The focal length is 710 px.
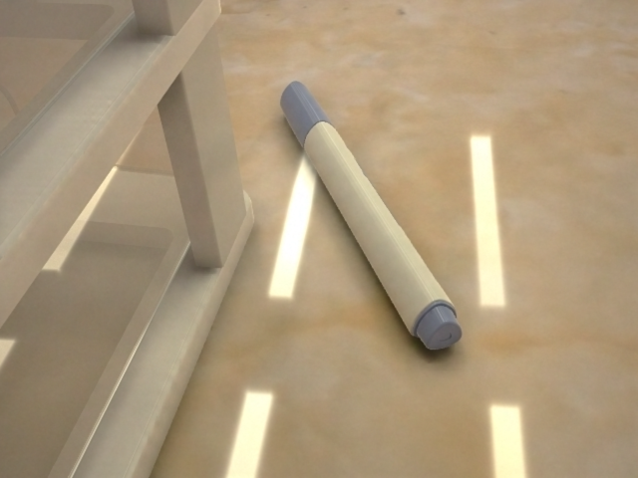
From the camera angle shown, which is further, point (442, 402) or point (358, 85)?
point (358, 85)

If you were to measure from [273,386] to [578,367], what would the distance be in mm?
73

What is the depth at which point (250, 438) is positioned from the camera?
6.29 inches

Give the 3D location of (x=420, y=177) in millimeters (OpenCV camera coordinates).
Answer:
(33, -20, 228)

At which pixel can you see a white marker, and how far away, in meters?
(435, 322), 0.168 meters

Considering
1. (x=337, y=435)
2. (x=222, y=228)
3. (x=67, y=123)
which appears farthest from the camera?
(x=222, y=228)

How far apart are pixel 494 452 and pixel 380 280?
55 mm

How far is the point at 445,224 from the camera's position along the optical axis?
0.690 feet

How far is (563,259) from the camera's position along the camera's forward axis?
19.7 cm

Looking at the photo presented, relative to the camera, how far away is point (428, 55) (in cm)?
29.0

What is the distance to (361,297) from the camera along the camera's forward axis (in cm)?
19.0

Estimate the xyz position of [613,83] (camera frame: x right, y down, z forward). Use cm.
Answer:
(11.0, -5.8, 26.5)

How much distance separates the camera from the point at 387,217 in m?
0.194

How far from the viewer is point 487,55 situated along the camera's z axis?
11.28 inches

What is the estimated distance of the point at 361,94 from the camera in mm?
270

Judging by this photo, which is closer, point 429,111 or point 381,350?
point 381,350

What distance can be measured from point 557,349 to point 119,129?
115 millimetres

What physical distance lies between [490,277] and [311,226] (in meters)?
0.055
